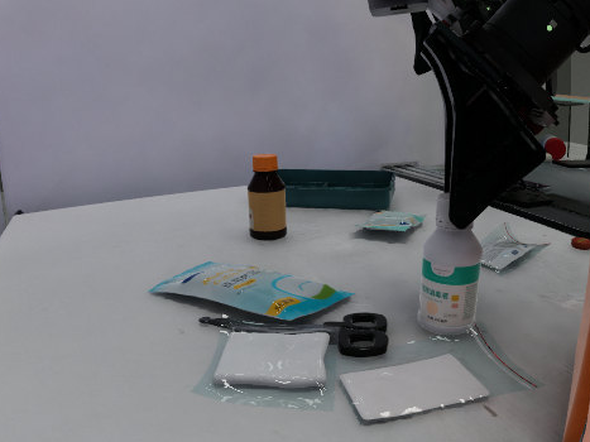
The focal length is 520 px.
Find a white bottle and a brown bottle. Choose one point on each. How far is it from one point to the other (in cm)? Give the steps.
White bottle: pixel (452, 254), depth ≈ 34.1 cm
Brown bottle: pixel (262, 202), depth ≈ 59.2 cm
Gap in the image plane ≈ 13.6 cm
Depth gap = 59.2 - 34.1 = 25.1 cm
Total distance = √(gap in the image plane² + depth gap²) = √(13.6² + 25.1²) = 28.5 cm
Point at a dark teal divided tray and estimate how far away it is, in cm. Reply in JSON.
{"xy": [350, 196], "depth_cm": 71.8}
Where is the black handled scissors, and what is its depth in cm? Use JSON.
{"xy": [360, 335], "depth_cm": 36.0}
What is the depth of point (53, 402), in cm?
30.8
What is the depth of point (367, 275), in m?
0.49
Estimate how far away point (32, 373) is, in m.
0.34
